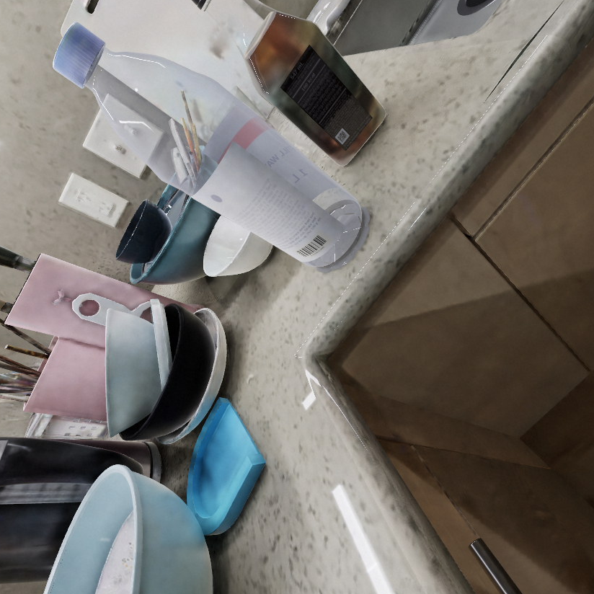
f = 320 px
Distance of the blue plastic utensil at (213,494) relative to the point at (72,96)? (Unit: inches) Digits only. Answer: 29.1
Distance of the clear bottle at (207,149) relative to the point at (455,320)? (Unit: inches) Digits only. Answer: 13.9
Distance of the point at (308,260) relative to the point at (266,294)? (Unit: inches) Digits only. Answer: 4.6
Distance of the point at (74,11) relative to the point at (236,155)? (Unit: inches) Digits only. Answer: 24.4
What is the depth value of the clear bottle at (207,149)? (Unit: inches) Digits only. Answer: 8.3
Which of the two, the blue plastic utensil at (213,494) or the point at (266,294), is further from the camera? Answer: point at (266,294)
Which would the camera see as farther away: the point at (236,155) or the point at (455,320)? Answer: point at (455,320)
